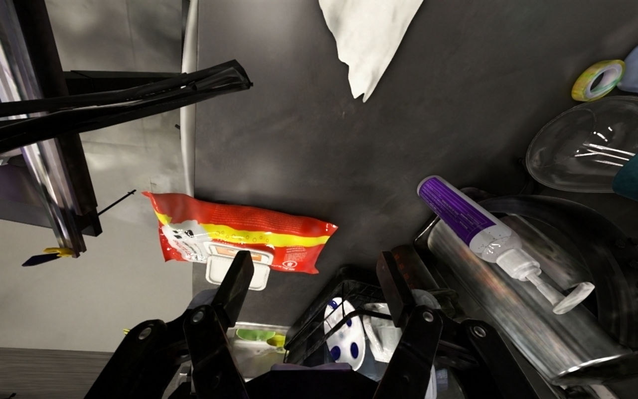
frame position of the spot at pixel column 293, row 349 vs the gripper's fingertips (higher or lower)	lower
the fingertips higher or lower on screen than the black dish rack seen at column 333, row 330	higher
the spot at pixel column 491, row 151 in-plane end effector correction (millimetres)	285 right, 16 up
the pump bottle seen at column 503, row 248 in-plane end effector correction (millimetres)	201 right, 47 down
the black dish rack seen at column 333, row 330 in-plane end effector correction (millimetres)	31 right, 295 down
